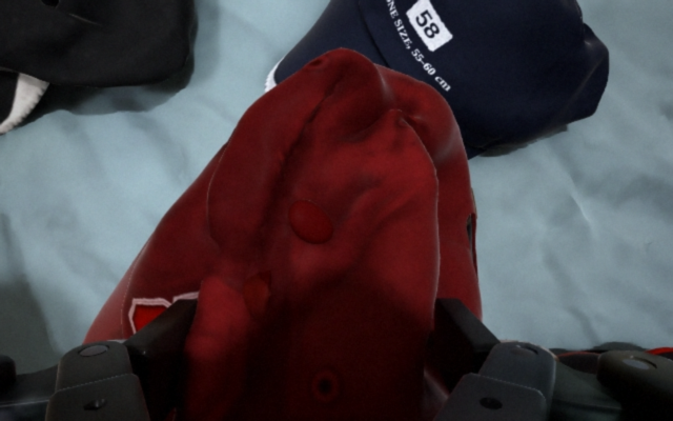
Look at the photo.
What's nearer the camera in this picture, the point at [416, 148] or the point at [85, 122]? The point at [416, 148]
What's nearer the camera in this picture, the point at [577, 363] or the point at [621, 298]? The point at [577, 363]
What's nearer the camera in this picture, the point at [463, 308] or the point at [388, 385]? The point at [388, 385]
Tell me the distance from the viewpoint to the point at [113, 21]. 269 mm
Judging from the image, how far is the point at [463, 308] from the point at [621, 298]? 246 mm
What's the as-the-crow-flies distance from the point at [113, 21] to the point at [416, 148]? 248 mm
